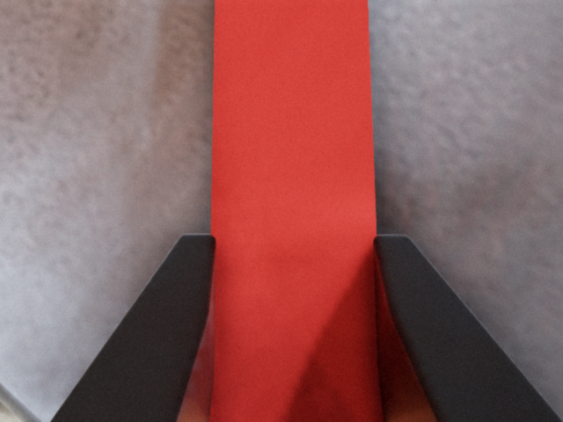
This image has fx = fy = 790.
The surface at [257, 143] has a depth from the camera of 0.092 m.
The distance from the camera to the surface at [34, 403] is 0.119 m.
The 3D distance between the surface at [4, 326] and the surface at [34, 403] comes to 0.013 m.
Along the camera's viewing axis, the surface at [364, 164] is 0.092 m out.
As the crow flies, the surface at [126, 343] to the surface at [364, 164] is 0.035 m.
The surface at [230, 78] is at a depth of 0.094 m.
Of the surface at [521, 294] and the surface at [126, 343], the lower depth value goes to the surface at [126, 343].
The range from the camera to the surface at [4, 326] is 0.123 m.
